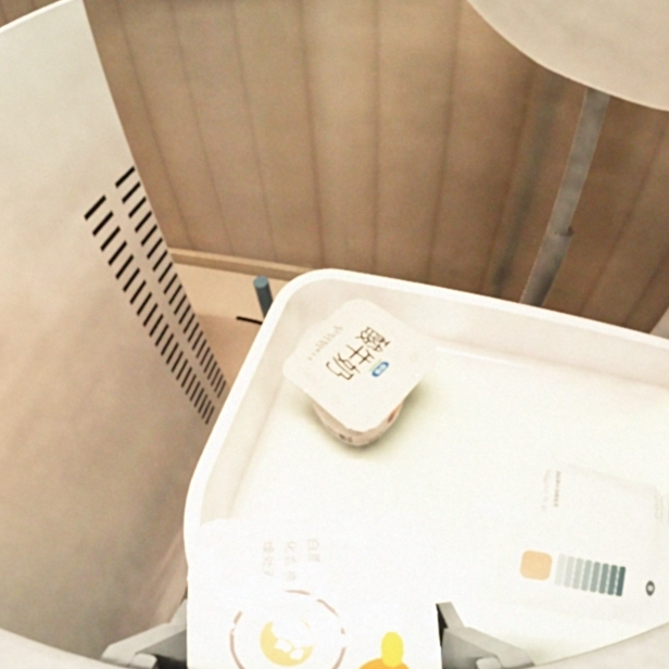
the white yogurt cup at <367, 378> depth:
21.5 cm
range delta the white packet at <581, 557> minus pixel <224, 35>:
-17.0 cm
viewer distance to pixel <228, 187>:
53.9 cm
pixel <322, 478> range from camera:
24.5 cm
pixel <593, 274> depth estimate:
47.0 cm
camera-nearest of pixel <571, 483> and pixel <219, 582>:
pixel <219, 582>
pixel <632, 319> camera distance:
49.9 cm
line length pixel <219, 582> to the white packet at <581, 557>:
21.1 cm
